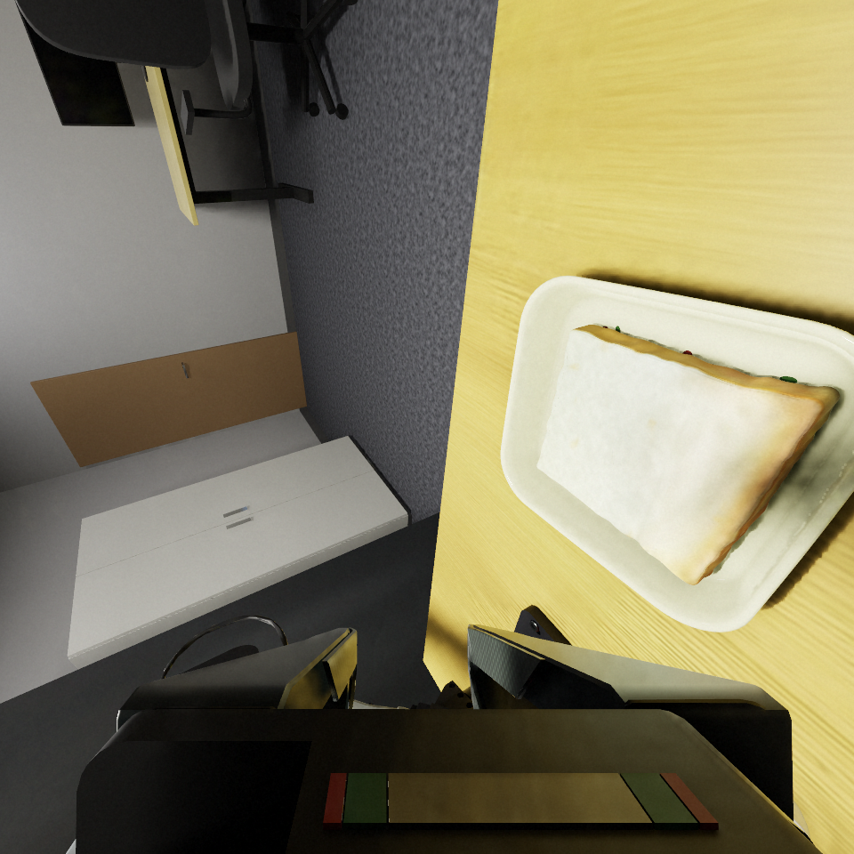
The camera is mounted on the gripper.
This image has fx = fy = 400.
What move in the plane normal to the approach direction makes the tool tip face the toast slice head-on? right 12.8 cm, then up 5.5 cm
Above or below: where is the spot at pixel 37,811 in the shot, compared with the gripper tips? below
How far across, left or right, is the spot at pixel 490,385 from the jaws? right 7.5 cm
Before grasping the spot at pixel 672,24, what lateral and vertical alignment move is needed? right 10.4 cm, then up 22.8 cm
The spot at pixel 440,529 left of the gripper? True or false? false
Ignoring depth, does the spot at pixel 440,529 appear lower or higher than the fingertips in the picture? higher
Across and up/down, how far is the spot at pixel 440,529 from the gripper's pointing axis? right 5.8 cm, then down 4.4 cm
